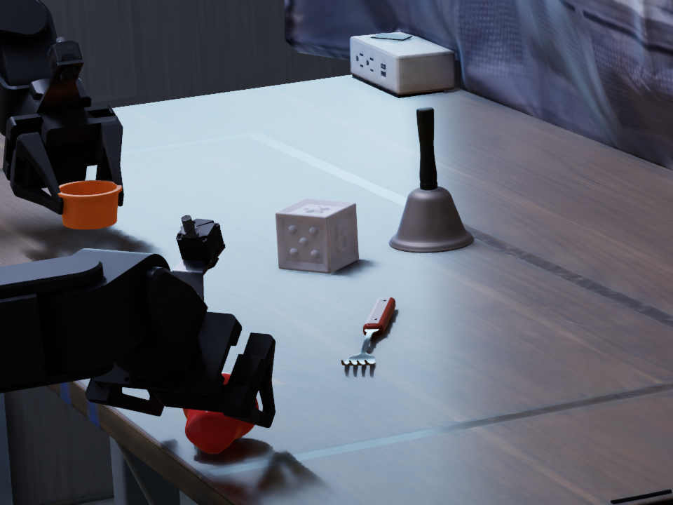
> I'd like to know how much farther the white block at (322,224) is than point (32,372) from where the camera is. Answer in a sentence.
The difference in camera distance, the white block at (322,224) minus point (32,372), is 0.67 m.
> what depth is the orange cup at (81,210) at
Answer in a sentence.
Relative to the camera, the orange cup at (81,210) sits at a depth of 3.03 m.
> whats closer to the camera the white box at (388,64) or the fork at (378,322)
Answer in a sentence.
Of the white box at (388,64) and the fork at (378,322), the one in front from the camera's view is the fork.
